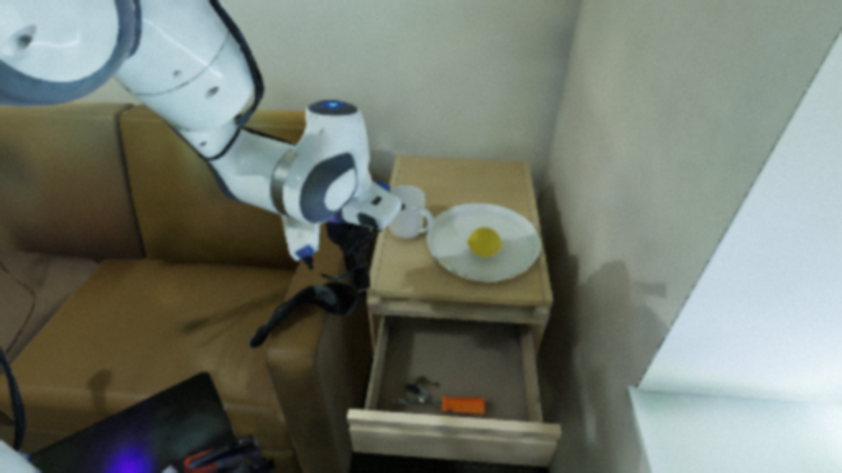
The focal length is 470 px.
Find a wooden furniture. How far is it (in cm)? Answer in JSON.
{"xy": [533, 314], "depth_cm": 99.5}
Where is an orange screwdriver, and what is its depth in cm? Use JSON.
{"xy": [459, 403], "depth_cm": 96.3}
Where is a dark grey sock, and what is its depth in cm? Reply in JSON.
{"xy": [342, 299], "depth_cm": 106.2}
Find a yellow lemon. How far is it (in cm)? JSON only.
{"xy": [489, 242], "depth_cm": 102.6}
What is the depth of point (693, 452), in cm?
70.3
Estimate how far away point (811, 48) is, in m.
0.44
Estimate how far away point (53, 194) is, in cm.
140.2
